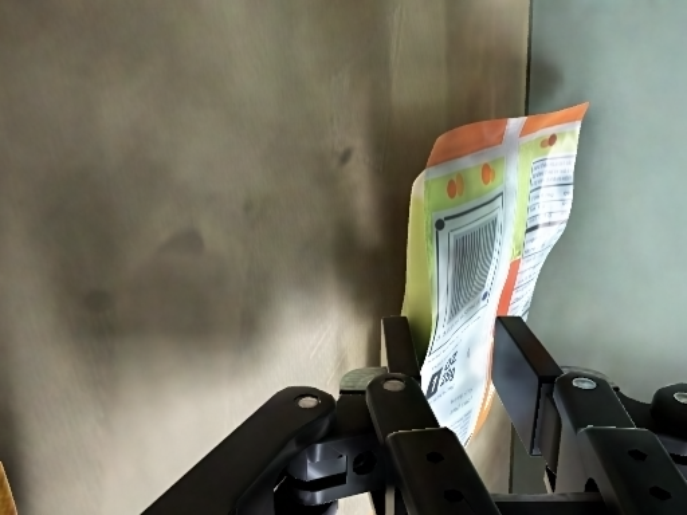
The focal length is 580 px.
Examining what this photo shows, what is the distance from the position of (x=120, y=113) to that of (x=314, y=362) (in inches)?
3.60

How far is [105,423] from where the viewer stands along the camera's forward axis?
11.8 cm

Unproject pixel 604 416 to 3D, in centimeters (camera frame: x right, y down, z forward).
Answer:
(5.0, 3.0, 11.0)

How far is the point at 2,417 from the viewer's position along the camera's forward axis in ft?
0.334

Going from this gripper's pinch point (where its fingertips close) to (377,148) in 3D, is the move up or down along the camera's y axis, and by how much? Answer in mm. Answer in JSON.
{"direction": "up", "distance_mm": 59}

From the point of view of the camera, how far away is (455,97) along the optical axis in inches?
8.02

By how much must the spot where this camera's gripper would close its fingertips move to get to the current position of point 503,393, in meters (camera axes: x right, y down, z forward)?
(0.013, 0.011, -0.011)

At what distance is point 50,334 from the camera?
0.347 feet

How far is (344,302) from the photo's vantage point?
0.176m

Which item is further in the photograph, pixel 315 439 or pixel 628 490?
pixel 315 439

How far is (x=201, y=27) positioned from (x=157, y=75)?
0.049ft

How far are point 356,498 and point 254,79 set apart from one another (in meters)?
0.148

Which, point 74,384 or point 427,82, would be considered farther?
point 427,82

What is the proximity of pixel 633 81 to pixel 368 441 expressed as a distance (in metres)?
0.189

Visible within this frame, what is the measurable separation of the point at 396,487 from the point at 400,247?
4.24 inches

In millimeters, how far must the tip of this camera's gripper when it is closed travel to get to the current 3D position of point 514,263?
53

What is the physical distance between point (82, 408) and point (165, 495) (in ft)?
0.111

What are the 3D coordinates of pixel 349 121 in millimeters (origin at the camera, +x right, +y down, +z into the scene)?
(2, -38, 161)

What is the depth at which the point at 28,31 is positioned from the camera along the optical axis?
93 mm

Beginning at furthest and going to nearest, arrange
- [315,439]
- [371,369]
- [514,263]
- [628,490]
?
1. [514,263]
2. [371,369]
3. [315,439]
4. [628,490]

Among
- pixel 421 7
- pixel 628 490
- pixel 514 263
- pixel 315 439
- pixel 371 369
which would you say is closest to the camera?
pixel 628 490

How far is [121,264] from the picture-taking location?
11.4 centimetres

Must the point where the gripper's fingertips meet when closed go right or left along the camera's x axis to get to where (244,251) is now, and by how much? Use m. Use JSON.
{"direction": "left", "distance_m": 0.055}

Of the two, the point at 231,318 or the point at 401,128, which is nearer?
the point at 231,318

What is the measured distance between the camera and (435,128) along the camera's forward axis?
19.7cm

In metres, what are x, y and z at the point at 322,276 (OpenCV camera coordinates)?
(-0.006, 0.006, 0.165)

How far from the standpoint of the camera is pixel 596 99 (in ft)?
0.782
